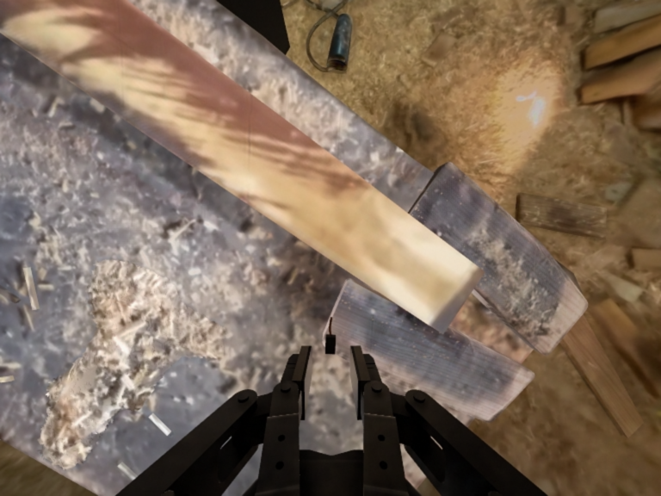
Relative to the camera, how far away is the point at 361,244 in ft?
0.37

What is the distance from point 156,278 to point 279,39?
2.648ft

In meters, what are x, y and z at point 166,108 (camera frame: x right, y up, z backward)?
(-0.078, 0.067, -0.107)

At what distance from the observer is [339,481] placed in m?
0.07

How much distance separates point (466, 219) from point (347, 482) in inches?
6.97

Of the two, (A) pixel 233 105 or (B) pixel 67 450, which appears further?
(B) pixel 67 450

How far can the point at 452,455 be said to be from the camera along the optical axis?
0.263 ft

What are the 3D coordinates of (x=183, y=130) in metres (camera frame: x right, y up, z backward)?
(-0.071, 0.057, -0.108)

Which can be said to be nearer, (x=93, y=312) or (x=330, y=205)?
(x=330, y=205)

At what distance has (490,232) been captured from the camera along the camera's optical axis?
0.18 metres

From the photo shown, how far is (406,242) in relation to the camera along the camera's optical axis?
0.374 feet

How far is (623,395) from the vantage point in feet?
1.71

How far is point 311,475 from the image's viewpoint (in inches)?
2.80

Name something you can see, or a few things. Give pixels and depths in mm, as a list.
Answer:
- grey wooden board [444,207]: 176 mm
- long yellow wooden plank [85,52]: 104 mm

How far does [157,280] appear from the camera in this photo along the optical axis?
19.0 cm

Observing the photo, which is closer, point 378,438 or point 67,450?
point 378,438

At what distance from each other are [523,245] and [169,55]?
25.7 cm

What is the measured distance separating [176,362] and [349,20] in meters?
0.94
